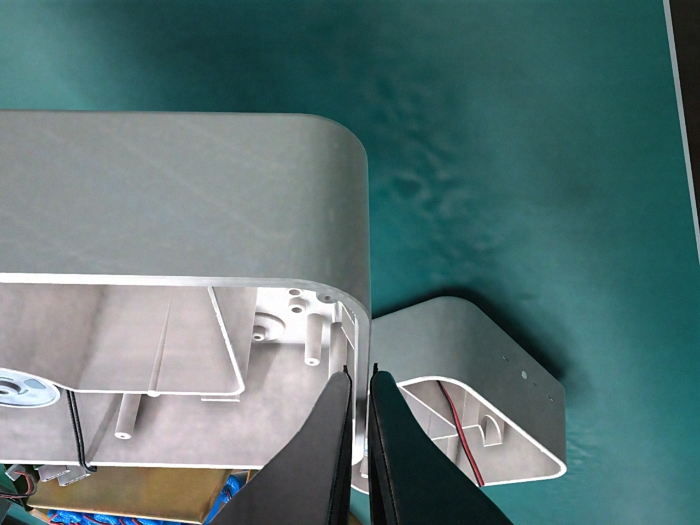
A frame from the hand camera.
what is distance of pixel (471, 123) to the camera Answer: about 21.0 cm
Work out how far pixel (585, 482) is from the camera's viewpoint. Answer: about 40.0 cm
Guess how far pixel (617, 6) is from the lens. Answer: about 17.1 cm
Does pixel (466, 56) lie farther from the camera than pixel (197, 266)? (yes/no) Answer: yes
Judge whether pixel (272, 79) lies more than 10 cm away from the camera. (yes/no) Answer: yes
